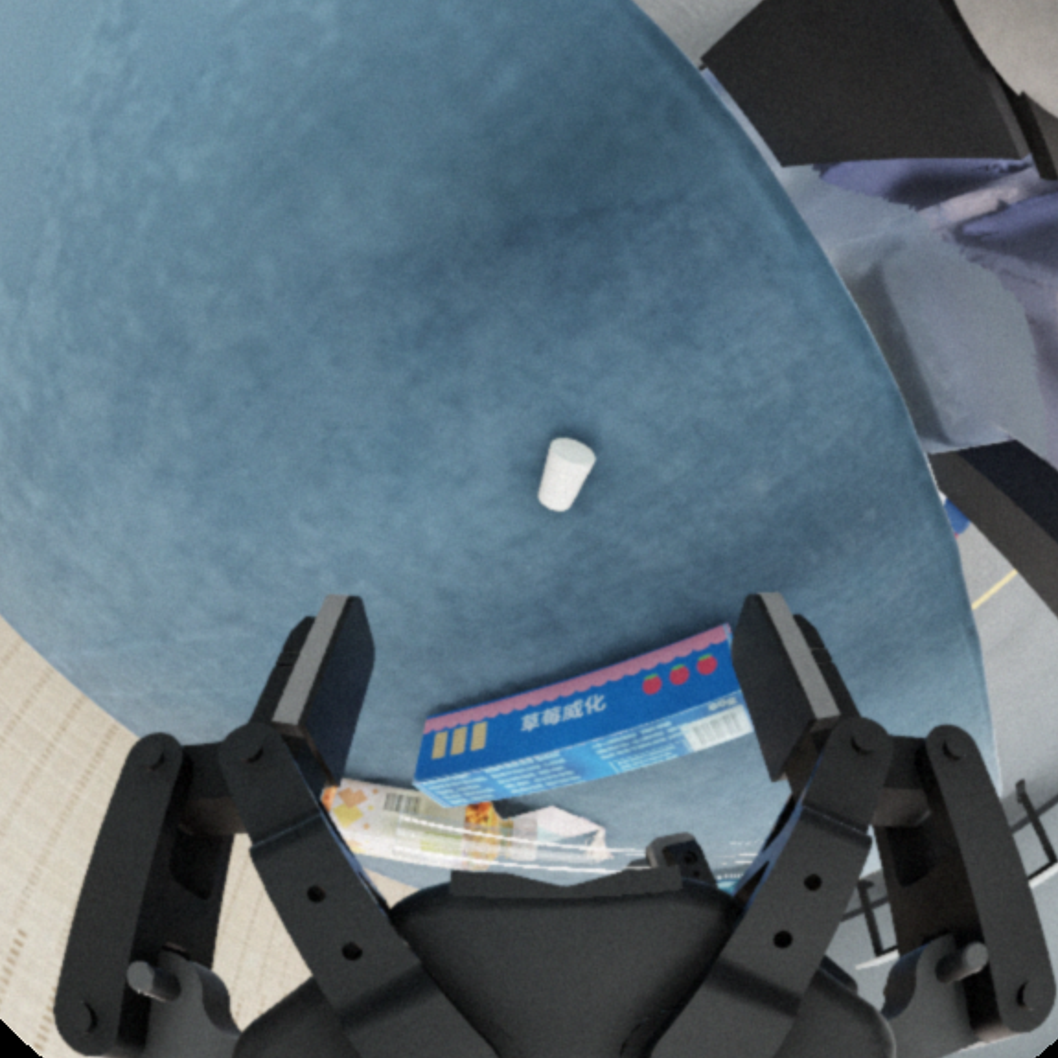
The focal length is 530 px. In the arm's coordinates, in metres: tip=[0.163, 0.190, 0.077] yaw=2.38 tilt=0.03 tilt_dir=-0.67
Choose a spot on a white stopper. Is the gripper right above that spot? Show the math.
White stopper: pixel (563, 490)
Where the gripper would land: (556, 411)
Gap right in the image ≈ 0.004 m
Gap up in the image ≈ -0.028 m
Image right, in the arm's axes = (cos(yaw), sin(yaw)) = (cos(2.38), sin(2.38)) = (-0.724, 0.690)
Image up, in the arm's axes = (-sin(yaw), cos(yaw)) = (-0.690, -0.724)
Move = gap right * image right + gap up * image up = 0.004 * (-0.724, 0.690) + (-0.028) * (-0.690, -0.724) = (0.016, 0.023) m
Target = tip + move = (0.163, 0.190) + (0.016, 0.023) = (0.179, 0.213) m
Length of the move = sqrt(0.016^2 + 0.023^2) = 0.028 m
Lined up (within 0.02 m)? 0.028 >= 0.02, so no
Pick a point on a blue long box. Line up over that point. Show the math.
Blue long box: pixel (532, 747)
Where the gripper would land: (556, 411)
Gap right in the image ≈ -0.009 m
Gap up in the image ≈ -0.182 m
Image right, in the arm's axes = (cos(yaw), sin(yaw)) = (cos(2.38), sin(2.38)) = (-0.724, 0.690)
Image up, in the arm's axes = (-sin(yaw), cos(yaw)) = (-0.690, -0.724)
Move = gap right * image right + gap up * image up = -0.009 * (-0.724, 0.690) + (-0.182) * (-0.690, -0.724) = (0.132, 0.126) m
Target = tip + move = (0.163, 0.190) + (0.132, 0.126) = (0.295, 0.316) m
Length of the move = sqrt(0.132^2 + 0.126^2) = 0.182 m
Lined up to begin with (within 0.02 m)? 0.182 >= 0.02, so no
